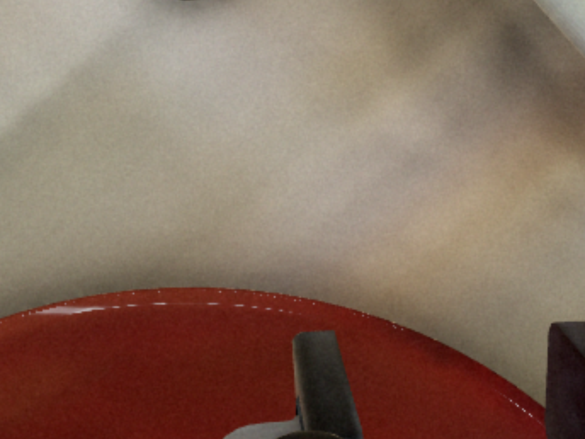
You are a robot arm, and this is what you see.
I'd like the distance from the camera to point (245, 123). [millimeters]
246 millimeters.
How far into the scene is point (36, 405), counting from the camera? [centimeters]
24 centimeters.
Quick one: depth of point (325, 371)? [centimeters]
15 centimeters.
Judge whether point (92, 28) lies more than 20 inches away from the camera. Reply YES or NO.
NO.
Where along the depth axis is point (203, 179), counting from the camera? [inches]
10 inches.
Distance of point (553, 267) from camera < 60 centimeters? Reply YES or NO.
YES.
